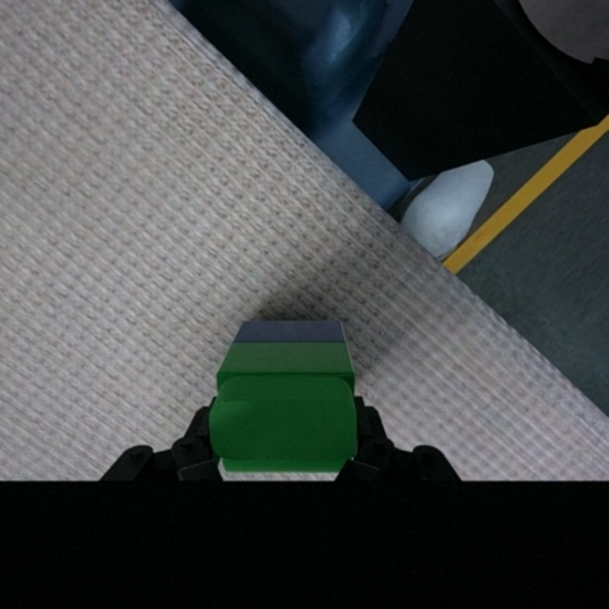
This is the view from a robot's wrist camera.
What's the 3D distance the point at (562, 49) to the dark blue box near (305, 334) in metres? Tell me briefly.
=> Straight line: 0.215 m.
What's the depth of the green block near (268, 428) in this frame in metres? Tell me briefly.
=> 0.158 m from the camera.
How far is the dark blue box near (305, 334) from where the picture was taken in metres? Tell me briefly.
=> 0.222 m or so.
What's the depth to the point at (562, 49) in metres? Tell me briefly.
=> About 0.217 m.
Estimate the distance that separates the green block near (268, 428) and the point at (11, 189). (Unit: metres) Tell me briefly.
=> My estimate is 0.228 m.
